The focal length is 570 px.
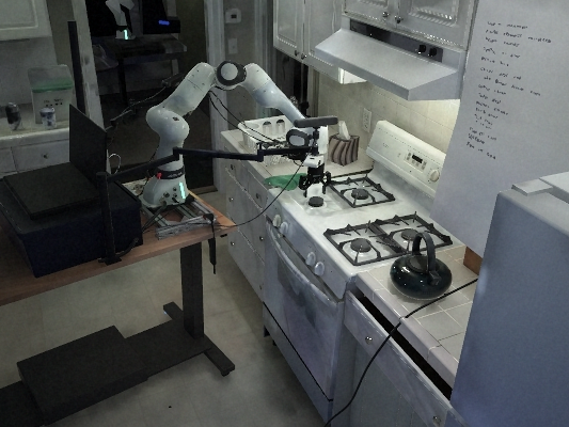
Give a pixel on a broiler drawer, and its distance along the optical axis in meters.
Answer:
[296, 366], 2.641 meters

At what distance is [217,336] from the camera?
311.8 centimetres

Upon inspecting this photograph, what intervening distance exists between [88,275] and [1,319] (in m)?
1.48

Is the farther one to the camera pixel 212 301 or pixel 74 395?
pixel 212 301

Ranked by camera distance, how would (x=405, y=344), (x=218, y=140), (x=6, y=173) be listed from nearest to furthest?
1. (x=405, y=344)
2. (x=6, y=173)
3. (x=218, y=140)

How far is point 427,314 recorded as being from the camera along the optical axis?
186.9 cm

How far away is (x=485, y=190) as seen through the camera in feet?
5.83

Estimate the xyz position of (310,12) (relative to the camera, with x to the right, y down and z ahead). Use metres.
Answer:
(0.120, -0.945, 2.692)

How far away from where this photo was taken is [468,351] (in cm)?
119.5

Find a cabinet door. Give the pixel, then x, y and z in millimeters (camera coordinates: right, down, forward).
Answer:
(285, 32), at (5, -940, 2975)

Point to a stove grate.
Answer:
[390,236]

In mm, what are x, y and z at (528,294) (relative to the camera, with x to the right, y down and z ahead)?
(427, 141, 1014)

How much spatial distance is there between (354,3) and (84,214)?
4.423 feet

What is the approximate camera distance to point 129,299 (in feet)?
11.13

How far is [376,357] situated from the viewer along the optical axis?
6.394ft

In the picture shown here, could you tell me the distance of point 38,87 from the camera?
10.609 feet

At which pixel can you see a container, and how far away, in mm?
[57, 84], 3270 mm

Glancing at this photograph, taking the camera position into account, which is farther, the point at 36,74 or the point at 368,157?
the point at 36,74

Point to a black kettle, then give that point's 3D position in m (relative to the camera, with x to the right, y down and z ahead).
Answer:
(411, 280), at (0.418, 0.220, 1.899)

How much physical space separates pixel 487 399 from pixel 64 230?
150.3 centimetres

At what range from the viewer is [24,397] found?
2.54 metres

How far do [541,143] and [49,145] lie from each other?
8.805ft
